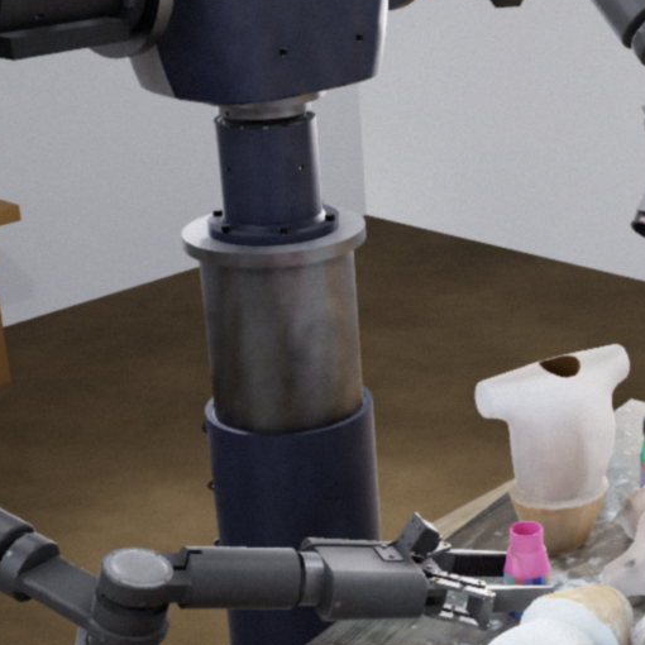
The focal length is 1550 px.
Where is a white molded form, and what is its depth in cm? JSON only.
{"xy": [550, 417], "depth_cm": 135.9}
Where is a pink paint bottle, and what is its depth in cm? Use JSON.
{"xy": [526, 564], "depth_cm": 131.0}
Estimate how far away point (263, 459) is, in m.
1.60
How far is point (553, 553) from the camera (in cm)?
143.5
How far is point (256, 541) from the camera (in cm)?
164.2
